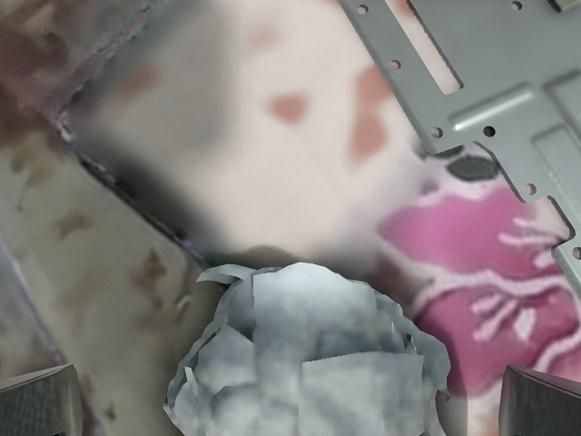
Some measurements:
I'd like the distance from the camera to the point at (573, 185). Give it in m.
0.122 meters
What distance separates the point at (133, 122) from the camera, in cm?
12.9 centimeters
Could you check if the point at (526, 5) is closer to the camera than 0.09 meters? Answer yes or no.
no
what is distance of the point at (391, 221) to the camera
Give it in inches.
4.8 inches
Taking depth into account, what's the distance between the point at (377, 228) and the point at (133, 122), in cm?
6.2 centimeters
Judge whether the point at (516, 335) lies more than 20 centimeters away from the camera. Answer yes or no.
no
